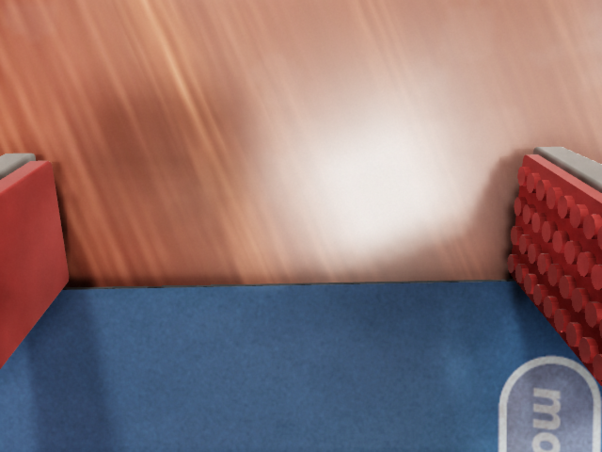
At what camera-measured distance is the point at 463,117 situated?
10.7cm

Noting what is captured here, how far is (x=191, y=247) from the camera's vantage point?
10.7 centimetres

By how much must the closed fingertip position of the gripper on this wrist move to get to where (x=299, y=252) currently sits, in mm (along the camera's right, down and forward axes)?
(2, 9, -3)

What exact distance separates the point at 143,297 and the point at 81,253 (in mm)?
14

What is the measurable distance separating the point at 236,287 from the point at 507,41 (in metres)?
0.063

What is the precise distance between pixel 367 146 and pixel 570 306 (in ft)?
0.139

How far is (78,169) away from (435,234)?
63mm

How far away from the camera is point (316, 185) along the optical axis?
0.107 metres

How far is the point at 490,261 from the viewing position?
0.109 m

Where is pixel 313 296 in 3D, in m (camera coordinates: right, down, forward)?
(0.002, 0.012, 0.105)

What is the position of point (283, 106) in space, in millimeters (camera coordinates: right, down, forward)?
(-3, -21, 106)

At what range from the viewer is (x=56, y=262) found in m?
0.100

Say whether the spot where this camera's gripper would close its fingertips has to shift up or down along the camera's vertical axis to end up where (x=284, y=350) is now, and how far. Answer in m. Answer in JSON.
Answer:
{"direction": "down", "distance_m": 0.026}

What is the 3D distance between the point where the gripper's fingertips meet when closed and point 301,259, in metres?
0.011

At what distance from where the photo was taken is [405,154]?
107mm

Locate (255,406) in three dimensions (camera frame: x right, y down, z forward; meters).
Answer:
(-0.008, 0.031, 0.106)

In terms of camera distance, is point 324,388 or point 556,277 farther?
point 324,388

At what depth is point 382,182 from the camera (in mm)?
107

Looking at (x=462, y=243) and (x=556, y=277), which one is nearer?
(x=556, y=277)

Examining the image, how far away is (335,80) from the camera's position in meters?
0.106

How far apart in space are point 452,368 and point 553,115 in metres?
0.048

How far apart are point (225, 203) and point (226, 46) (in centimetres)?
2.7

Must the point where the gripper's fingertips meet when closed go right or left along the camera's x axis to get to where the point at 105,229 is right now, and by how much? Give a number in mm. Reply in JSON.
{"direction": "left", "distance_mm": 32}

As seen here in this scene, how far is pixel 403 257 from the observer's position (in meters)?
0.108
